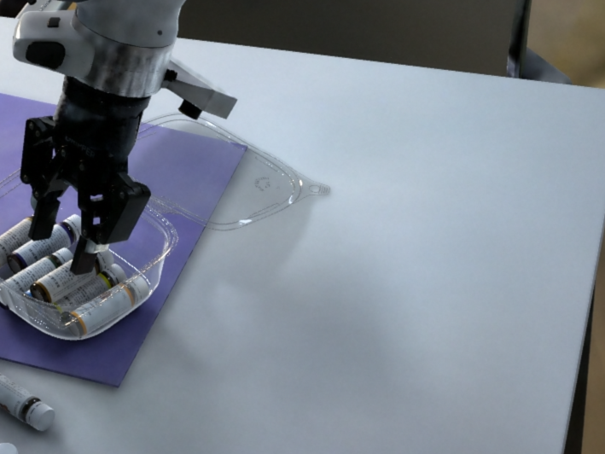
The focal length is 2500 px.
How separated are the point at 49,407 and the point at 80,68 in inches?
11.35

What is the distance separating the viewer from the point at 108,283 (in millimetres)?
2211

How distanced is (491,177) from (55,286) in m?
0.43

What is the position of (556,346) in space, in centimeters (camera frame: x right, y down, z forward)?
(22.1, 10.4, 217.9)

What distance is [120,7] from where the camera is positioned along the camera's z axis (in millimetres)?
2046

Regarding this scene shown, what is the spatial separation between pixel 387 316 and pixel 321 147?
233 mm

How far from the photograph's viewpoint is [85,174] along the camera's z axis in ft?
6.97

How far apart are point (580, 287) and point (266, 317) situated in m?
0.28

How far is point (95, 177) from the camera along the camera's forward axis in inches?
83.81

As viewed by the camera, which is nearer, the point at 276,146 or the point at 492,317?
the point at 492,317

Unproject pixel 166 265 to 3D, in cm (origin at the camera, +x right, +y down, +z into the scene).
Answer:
(-12.2, 3.5, 225.8)

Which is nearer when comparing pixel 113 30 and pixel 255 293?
pixel 113 30

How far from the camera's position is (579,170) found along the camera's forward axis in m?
2.35

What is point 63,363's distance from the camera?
85.47 inches

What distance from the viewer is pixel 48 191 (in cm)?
217.2

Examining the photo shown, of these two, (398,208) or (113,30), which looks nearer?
(113,30)

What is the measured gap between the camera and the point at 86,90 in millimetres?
2083

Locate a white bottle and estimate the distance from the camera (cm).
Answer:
(7,392), 212.1 cm
